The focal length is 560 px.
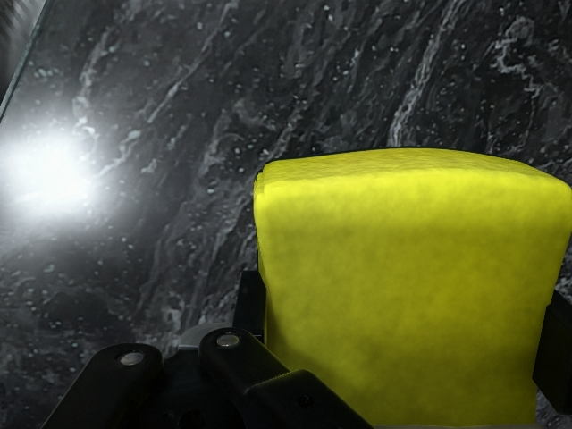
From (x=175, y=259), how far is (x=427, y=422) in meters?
0.119

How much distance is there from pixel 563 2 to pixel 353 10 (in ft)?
0.266

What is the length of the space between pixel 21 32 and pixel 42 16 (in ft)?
3.008

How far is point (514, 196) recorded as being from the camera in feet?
0.420

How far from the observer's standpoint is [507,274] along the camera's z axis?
5.26 inches

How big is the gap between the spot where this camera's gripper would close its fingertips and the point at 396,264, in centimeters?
3.6

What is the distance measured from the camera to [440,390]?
0.143 metres

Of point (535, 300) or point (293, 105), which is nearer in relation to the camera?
point (535, 300)

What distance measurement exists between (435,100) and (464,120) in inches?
0.56

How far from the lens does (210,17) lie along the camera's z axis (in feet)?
0.668

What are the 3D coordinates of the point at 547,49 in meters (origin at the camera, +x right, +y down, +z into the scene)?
(0.101, -0.064, 0.218)

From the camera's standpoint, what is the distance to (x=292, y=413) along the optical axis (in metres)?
0.086

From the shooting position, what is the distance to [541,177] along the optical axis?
129 mm

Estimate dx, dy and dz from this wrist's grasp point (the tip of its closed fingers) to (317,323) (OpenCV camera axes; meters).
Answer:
(-0.021, 0.004, -0.033)

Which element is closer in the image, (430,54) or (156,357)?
(156,357)

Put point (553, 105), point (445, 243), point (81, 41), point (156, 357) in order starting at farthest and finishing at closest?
point (553, 105) > point (81, 41) > point (445, 243) > point (156, 357)

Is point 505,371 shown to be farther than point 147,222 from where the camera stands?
No

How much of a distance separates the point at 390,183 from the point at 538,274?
4.2 cm

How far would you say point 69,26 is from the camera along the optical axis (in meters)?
0.200

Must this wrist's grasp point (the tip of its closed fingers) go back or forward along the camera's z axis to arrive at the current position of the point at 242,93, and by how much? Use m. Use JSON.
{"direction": "forward", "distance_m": 0.043}

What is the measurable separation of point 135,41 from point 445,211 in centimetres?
13.2

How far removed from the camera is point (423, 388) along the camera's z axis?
143 mm

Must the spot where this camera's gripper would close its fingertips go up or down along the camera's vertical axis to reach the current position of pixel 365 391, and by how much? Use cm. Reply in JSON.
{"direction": "down", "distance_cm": 2.2}

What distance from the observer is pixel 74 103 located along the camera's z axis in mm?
207

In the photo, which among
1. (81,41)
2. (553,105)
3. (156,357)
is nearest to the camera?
(156,357)

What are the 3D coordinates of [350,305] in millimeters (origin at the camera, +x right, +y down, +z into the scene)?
(16, 22, 136)

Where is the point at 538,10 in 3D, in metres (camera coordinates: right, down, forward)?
(0.096, -0.078, 0.214)
